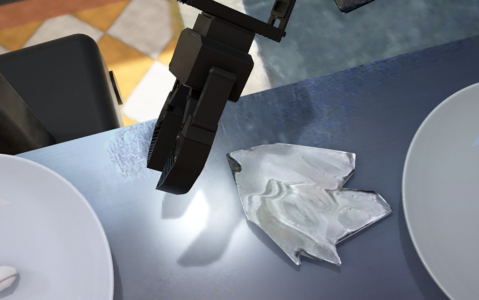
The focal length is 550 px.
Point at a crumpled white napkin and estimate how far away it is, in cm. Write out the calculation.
Position in the image: (305, 224)
Edge pixels: (259, 145), (351, 235)
Size in pixels = sqrt((351 - 259)**2 + (235 - 145)**2) = 129 px
Real size ~ 15.2 cm
Depth = focal length * real size / size in pixels = 550 * 15.2 / 129 = 64.8 cm
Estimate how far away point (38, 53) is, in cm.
139.6
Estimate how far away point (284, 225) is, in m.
0.614
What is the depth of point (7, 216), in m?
0.642
